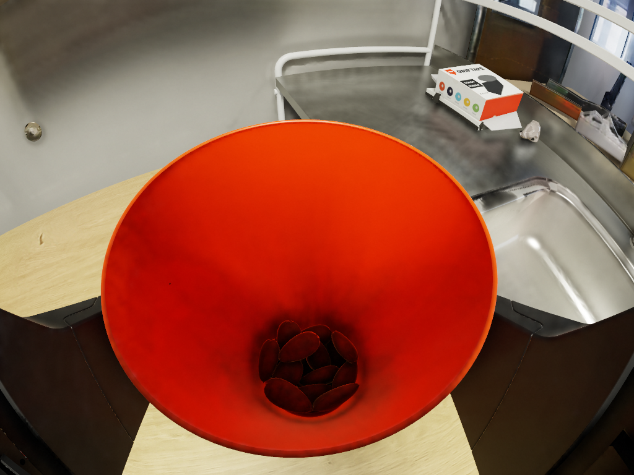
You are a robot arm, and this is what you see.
[request] How much distance separates the camera from pixel (330, 318)? A rough figure will do. Tell me briefly.
[reply] From where the picture was taken, pixel (330, 318) is about 0.15 meters away.
[request] which of pixel (0, 314) and pixel (247, 242) does the camera see from farther away
Tell me briefly.
[reply] In this photo, of pixel (0, 314) and pixel (247, 242), the more distant one is pixel (247, 242).
[request] Find the distance between pixel (252, 199) and the camera. A rough figure will do. Tell me briefly.
[reply] Along the camera's viewing axis, pixel (252, 199) is 0.10 meters out.
[request] Tell me the distance from the viewpoint to pixel (106, 323). A rough figure will do. Tell me briefly.
[reply] The distance between the lens and pixel (106, 323) is 0.04 meters.
[request] So is pixel (427, 455) further from the camera than 0.079 meters, would you say? True or false?
[reply] true
[request] More than 0.5 meters between the camera and pixel (299, 101)? True or false?
[reply] true
